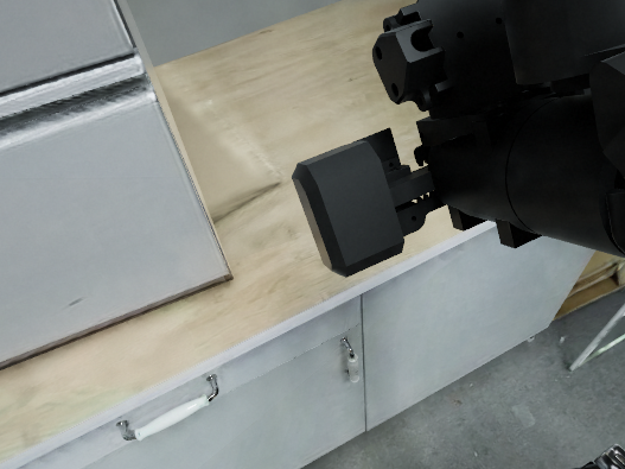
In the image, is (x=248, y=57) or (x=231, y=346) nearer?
(x=231, y=346)

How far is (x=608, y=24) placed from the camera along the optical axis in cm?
13.6

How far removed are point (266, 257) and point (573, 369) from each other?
1.142 metres

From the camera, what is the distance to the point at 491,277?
91.3 cm

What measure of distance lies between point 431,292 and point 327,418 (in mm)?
407

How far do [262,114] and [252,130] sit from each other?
4.2 cm

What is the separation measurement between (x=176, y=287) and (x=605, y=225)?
20.46 inches

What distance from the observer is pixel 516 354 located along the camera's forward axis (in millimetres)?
1469

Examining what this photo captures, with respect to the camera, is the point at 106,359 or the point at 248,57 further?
the point at 248,57

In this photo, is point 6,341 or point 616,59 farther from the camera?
point 6,341

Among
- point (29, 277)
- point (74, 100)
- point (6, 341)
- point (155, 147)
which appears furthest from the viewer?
point (6, 341)

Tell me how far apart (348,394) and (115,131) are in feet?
2.478

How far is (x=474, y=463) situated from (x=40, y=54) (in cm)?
135.3

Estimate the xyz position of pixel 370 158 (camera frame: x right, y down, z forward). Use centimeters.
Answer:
(2.8, -3.6, 23.8)

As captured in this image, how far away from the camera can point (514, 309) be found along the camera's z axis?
1.121 metres

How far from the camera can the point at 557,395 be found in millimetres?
1383

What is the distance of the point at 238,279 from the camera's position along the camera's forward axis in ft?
2.191

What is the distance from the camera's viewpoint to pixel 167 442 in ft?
2.502

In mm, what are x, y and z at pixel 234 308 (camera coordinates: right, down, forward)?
(-102, 96, 641)

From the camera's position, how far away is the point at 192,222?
20.90 inches

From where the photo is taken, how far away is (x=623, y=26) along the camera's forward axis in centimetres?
13.4

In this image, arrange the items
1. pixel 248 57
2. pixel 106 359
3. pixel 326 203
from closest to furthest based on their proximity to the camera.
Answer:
pixel 326 203
pixel 106 359
pixel 248 57

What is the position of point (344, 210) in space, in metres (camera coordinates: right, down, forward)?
(0.015, -0.011, 0.238)
